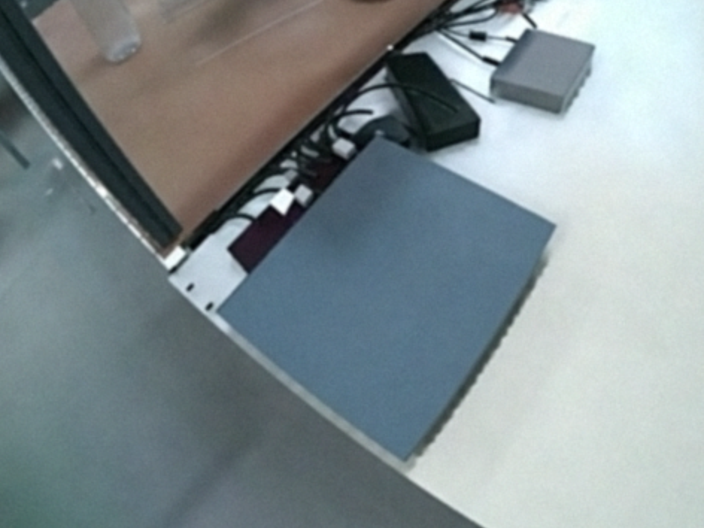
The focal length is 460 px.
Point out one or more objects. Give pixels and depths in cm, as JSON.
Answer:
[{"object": "gray electronic box", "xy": [536, 82], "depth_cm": 56.5}, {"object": "big adapter", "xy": [421, 67], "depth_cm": 61.0}, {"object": "translucent bottle", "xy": [117, 36], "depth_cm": 74.0}, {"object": "clear storage rack", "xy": [255, 0], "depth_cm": 70.3}]

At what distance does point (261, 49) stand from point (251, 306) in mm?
494

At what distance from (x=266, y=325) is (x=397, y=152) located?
25.5 centimetres

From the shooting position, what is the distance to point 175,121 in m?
0.672

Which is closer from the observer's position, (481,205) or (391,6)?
(481,205)

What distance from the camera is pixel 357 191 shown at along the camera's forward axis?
1.697ft

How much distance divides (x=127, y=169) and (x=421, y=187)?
328 millimetres

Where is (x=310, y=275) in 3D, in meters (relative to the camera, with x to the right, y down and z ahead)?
(-0.043, 0.012, 0.477)

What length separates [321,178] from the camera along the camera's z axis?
561 millimetres

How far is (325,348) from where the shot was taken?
43.9 cm

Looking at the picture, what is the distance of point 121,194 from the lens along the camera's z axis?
0.453 meters

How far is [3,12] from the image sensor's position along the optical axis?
9.87 inches

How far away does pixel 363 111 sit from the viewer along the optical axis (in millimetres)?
573

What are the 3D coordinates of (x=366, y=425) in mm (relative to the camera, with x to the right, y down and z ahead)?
(13, 148, 400)

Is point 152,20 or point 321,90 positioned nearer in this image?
point 321,90

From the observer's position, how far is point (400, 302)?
1.475 feet

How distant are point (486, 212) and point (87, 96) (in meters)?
0.784

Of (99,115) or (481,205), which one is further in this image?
(99,115)
